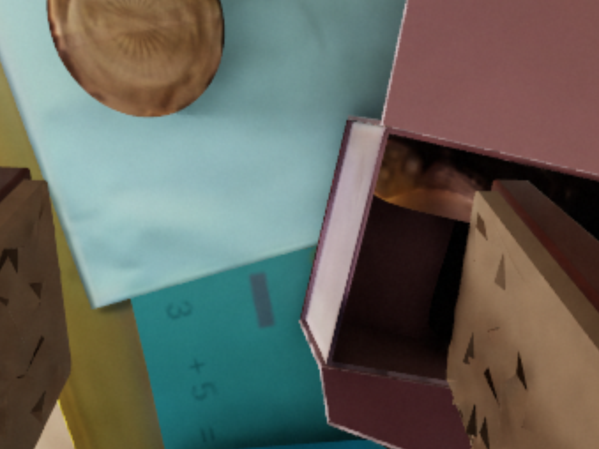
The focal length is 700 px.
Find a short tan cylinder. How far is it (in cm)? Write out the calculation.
Pixel: (158, 29)
Opposite edges: (48, 18), (224, 18)
Span in pixels = 224 - 48 = 176 px
True span ~ 6.1 cm
Distance from the camera = focal length * true span / span in pixels = 700 * 6.1 / 176 = 24.3 cm
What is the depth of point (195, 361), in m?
0.33
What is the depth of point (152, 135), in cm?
30.3
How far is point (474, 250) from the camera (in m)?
0.07
